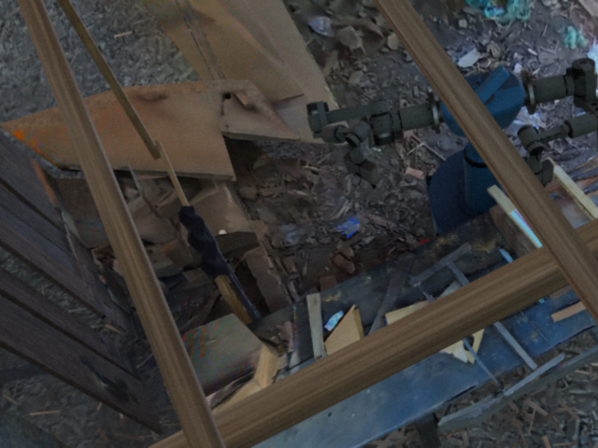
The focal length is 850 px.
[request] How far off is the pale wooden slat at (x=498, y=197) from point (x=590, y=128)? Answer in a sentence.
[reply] Between point (x=590, y=128) and the pale wooden slat at (x=498, y=197), the distance is 0.52 meters.
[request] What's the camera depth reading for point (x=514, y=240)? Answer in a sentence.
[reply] Along the camera's viewing axis, point (x=514, y=240) is 3.42 meters out.
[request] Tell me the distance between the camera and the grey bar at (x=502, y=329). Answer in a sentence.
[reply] In camera coordinates, the grey bar at (x=502, y=329) has a depth of 3.32 meters.
